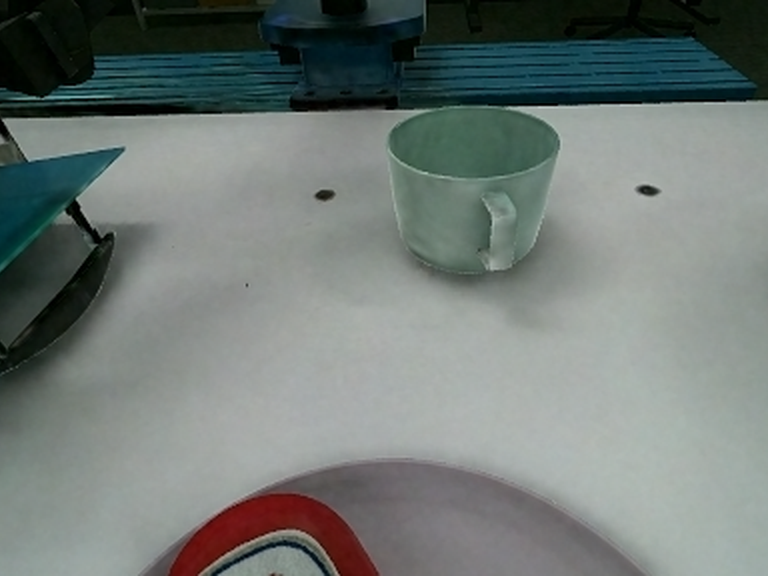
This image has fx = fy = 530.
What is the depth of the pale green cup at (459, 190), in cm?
37.9
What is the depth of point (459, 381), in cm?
32.7
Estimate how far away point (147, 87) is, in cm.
77.1
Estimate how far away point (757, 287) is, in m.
0.383
